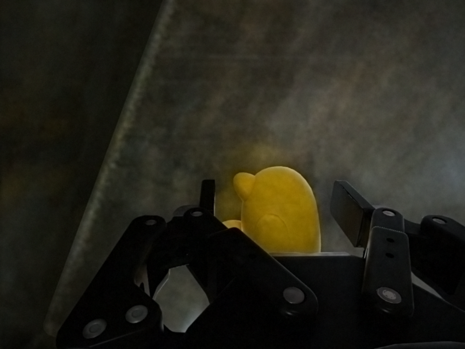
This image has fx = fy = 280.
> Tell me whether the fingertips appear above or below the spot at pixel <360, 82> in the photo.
below
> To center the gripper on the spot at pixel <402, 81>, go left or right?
right
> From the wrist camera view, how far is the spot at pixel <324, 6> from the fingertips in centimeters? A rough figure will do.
11
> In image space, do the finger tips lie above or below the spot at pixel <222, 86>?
below
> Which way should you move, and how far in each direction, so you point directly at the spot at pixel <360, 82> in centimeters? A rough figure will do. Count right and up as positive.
+6, +6
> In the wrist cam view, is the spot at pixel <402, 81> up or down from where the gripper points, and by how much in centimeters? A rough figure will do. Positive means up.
+6
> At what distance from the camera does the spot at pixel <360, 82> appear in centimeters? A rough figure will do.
17
